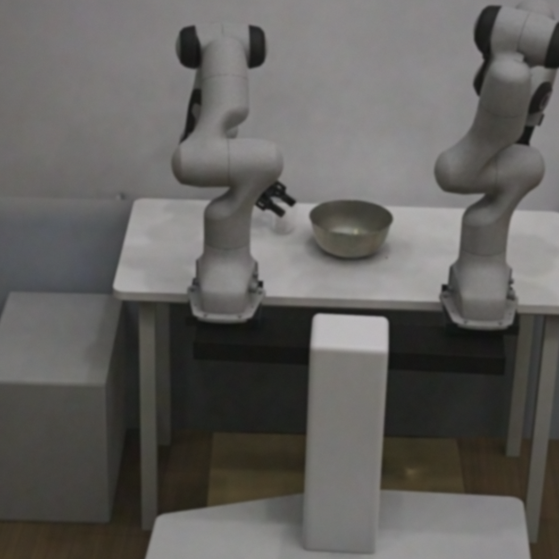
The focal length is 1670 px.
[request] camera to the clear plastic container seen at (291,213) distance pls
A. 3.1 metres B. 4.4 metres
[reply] B.
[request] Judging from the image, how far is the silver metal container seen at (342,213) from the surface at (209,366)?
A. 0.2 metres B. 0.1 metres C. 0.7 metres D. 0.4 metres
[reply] C.
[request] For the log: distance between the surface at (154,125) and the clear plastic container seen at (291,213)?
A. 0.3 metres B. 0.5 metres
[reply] B.
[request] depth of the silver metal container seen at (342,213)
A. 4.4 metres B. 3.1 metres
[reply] A.
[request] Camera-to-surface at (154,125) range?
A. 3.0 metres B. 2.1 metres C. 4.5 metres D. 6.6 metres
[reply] C.
